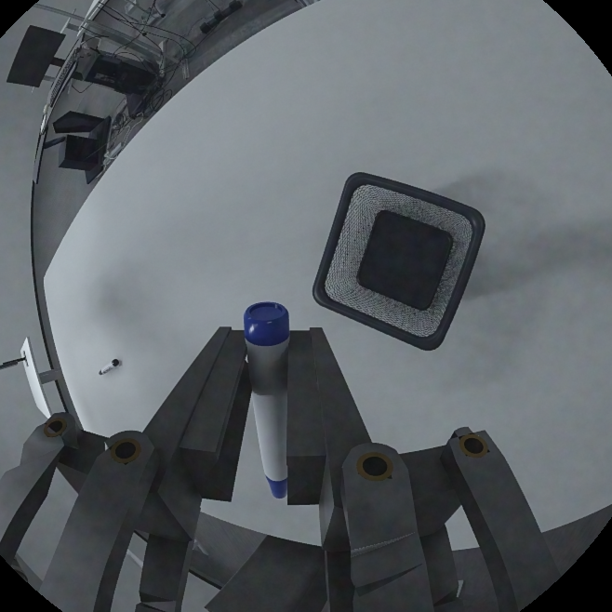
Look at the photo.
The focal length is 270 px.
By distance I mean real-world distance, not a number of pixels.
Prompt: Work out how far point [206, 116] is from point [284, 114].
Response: About 12.4 centimetres

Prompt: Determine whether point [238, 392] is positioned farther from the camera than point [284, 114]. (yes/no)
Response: No

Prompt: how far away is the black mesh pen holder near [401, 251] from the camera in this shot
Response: About 21.2 centimetres

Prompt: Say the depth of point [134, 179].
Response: About 34.9 centimetres

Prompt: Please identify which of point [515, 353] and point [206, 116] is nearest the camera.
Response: Point [515, 353]

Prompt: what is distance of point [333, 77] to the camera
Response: About 20.4 centimetres

